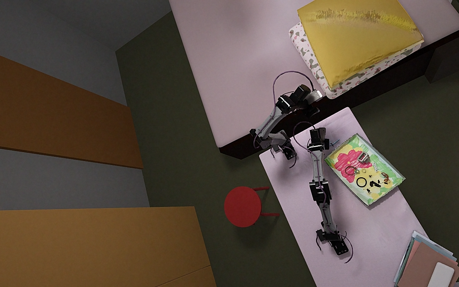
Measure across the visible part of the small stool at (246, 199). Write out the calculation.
Actual size ≈ 30.0 cm
Edges: (242, 186), (255, 222)
Size in the image = √((255 - 242)² + (222 - 186)²) = 38 px
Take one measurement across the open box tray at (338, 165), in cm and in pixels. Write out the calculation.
Actual size ≈ 26.6 cm
Edges: (347, 186), (380, 153)
Size in the image = √((380 - 347)² + (186 - 153)²) = 47 px
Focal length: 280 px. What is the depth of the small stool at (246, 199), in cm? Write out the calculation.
Distance from the camera = focal length · actual size / size in the image = 280 · 30.0 / 38 = 221.1 cm
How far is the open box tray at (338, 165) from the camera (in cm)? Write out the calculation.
Distance from the camera = focal length · actual size / size in the image = 280 · 26.6 / 47 = 158.5 cm
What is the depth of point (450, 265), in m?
1.350
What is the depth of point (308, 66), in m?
2.179
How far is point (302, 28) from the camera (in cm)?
213.2
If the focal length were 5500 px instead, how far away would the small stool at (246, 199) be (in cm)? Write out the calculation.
Distance from the camera = focal length · actual size / size in the image = 5500 · 30.0 / 38 = 4342.1 cm
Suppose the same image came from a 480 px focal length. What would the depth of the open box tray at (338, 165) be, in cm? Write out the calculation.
Distance from the camera = focal length · actual size / size in the image = 480 · 26.6 / 47 = 271.7 cm
